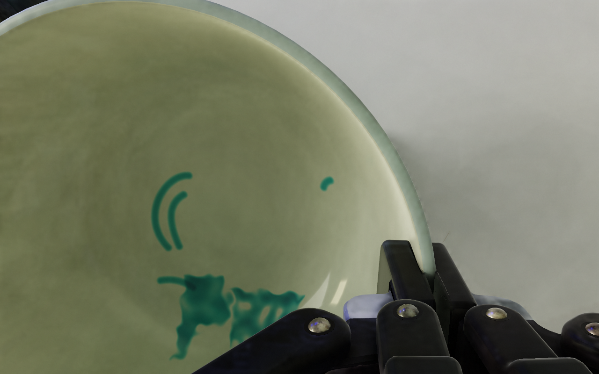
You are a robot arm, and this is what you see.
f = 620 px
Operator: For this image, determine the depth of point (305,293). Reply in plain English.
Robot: I'd estimate 22.6 centimetres.
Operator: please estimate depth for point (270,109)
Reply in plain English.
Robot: 21.0 centimetres, roughly.
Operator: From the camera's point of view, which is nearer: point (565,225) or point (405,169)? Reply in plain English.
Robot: Point (405,169) is closer.
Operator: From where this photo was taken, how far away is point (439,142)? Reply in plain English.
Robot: Its depth is about 26.0 centimetres.
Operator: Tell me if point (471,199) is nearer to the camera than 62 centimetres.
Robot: Yes
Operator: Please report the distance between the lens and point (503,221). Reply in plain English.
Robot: Depth: 26.3 centimetres.
